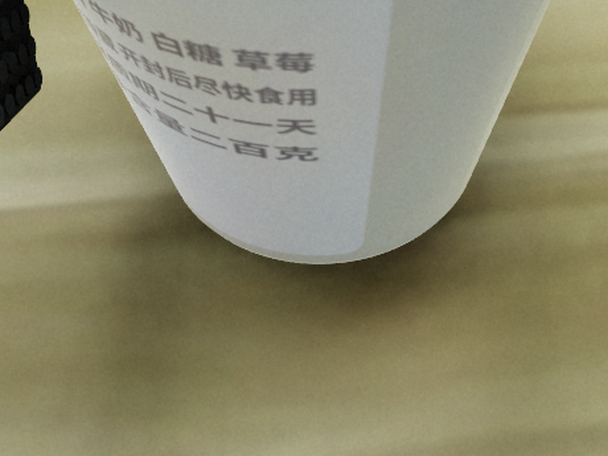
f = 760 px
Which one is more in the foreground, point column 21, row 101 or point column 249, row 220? point column 21, row 101
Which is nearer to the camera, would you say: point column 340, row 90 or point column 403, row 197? point column 340, row 90
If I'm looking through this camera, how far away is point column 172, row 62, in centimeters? 10.6
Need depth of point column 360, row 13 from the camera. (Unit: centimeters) 9.2
